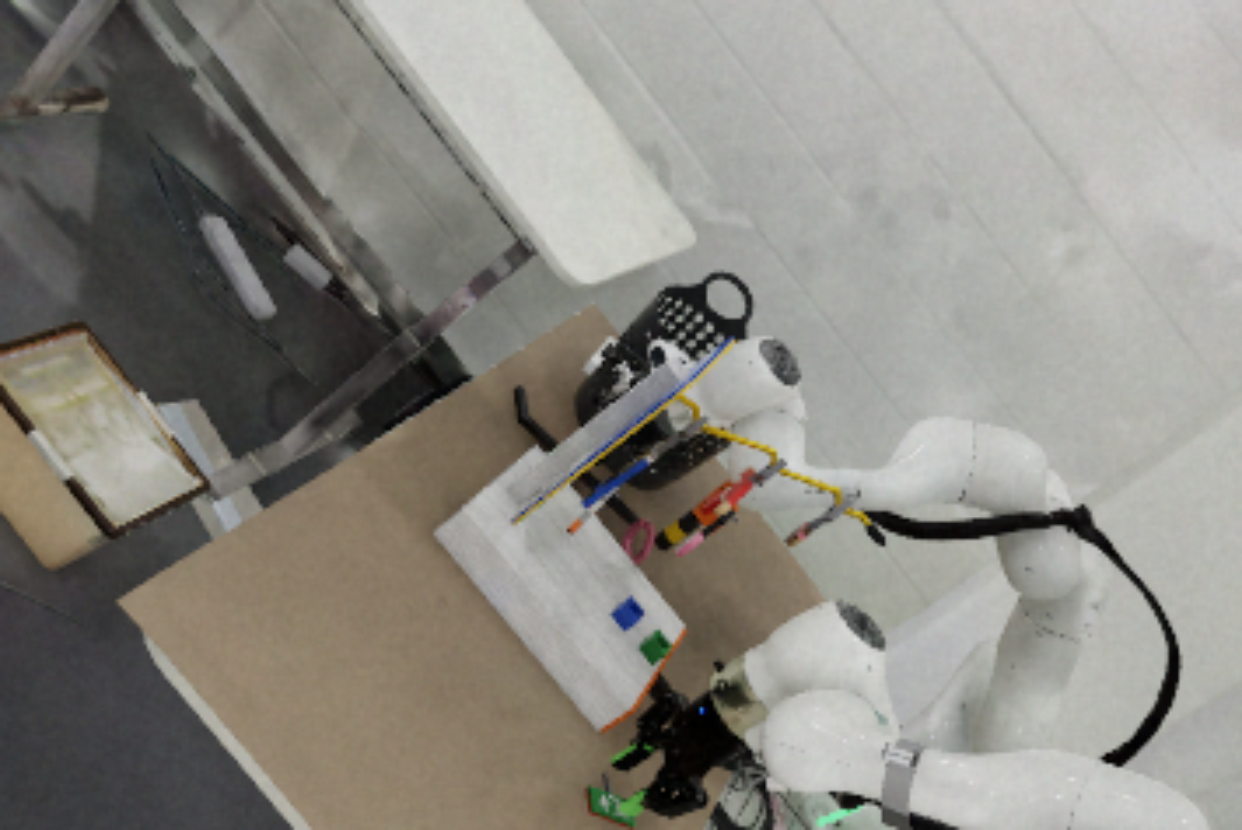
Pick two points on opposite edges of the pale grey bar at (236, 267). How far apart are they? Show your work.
True size ≈ 25.5 cm
Endpoints: (208, 217), (266, 318)
Apparent size = sqrt((266 - 208)^2 + (318 - 217)^2) = 116 px
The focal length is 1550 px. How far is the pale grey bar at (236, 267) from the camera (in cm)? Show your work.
Depth = focal length * true size / apparent size = 1550 * 25.5 / 116 = 340.7 cm
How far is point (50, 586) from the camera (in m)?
2.48
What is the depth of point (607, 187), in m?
2.77
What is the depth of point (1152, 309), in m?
3.26
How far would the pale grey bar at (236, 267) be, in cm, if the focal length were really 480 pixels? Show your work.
Depth = focal length * true size / apparent size = 480 * 25.5 / 116 = 105.5 cm
